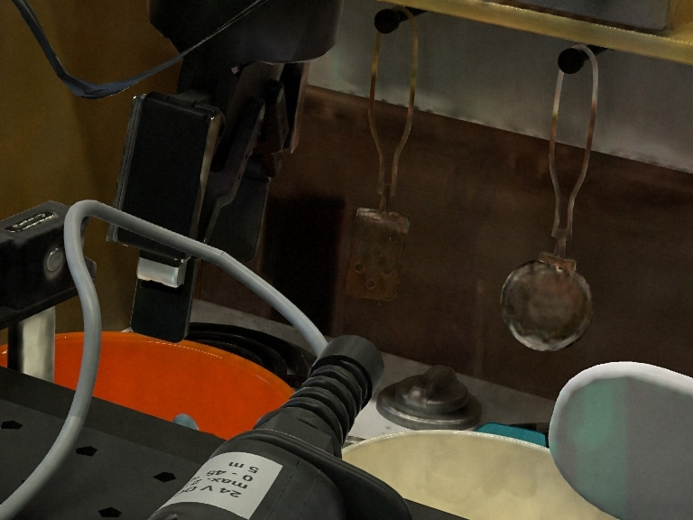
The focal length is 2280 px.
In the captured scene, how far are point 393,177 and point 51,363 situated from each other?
0.443 metres

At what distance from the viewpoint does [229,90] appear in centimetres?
85.6

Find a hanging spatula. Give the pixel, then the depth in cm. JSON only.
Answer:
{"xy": [362, 254], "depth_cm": 114.2}

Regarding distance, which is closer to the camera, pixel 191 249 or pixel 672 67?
pixel 191 249

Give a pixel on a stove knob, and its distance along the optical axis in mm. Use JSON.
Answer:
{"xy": [428, 387], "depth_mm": 1145}

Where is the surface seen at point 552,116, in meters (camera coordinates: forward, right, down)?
(1.074, 0.097, -0.068)

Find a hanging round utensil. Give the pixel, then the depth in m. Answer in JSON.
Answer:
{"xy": [545, 301], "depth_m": 1.108}

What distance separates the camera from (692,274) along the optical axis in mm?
1130

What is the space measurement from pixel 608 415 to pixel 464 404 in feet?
2.643

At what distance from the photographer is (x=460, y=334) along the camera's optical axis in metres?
1.204

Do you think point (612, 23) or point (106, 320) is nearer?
point (612, 23)

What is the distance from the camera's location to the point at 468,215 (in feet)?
3.877

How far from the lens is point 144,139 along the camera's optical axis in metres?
0.834

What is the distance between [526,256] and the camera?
1172mm

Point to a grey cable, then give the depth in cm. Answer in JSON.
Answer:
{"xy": [81, 277], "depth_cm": 60.7}

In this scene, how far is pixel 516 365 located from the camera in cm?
119.3

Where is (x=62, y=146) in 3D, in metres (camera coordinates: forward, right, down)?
(1.136, -0.141, -0.056)

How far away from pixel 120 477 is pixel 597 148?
548 mm

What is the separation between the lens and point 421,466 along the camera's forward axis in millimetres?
956

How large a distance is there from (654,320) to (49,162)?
31.2 cm

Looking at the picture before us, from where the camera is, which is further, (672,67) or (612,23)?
(672,67)
